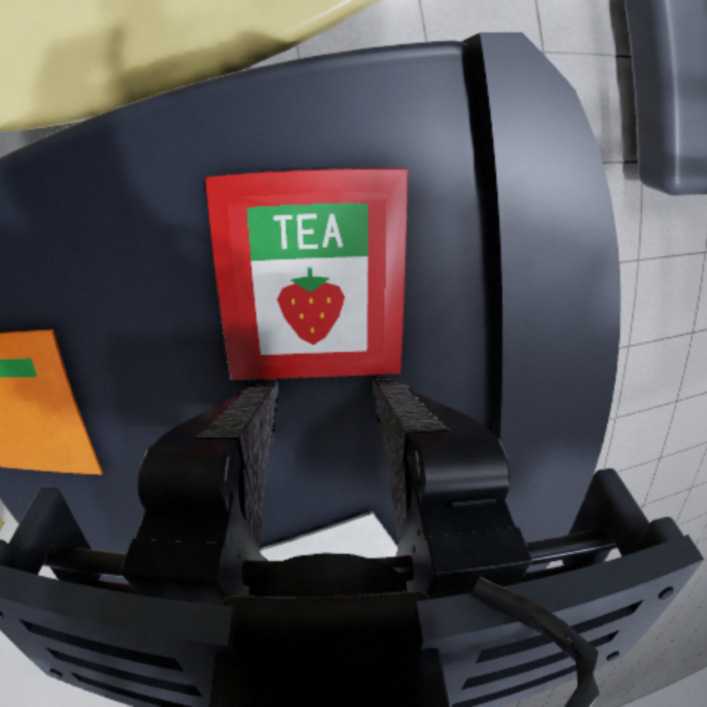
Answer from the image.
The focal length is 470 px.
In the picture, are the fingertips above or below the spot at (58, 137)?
In the picture, the fingertips are below the spot at (58, 137).
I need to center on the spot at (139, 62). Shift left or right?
The spot at (139, 62)? left.
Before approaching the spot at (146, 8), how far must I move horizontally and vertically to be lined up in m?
Adjust 0.148 m to the left and 0.207 m up.
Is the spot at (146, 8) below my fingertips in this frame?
No.
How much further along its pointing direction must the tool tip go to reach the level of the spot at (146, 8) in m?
Approx. 0.251 m.
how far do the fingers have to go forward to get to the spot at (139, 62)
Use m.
About 0.252 m, forward only.
